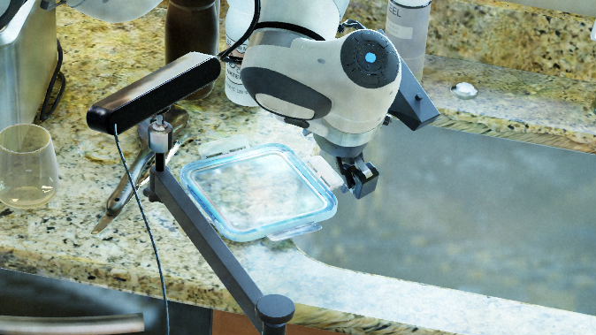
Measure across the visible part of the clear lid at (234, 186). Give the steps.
Physical span: about 21.4 cm
Endpoints: (179, 175), (336, 208)
Apparent span = sqrt((336 - 179)^2 + (208 - 175)^2) = 160 px
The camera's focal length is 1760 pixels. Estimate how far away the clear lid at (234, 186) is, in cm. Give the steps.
Depth = focal length * physical span / apparent span = 1760 * 21.4 / 160 = 235.4 cm
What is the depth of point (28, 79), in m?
2.318
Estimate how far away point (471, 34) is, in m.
2.588
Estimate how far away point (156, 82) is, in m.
1.892
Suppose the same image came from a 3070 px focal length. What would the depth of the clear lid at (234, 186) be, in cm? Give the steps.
Depth = focal length * physical span / apparent span = 3070 * 21.4 / 160 = 410.6 cm
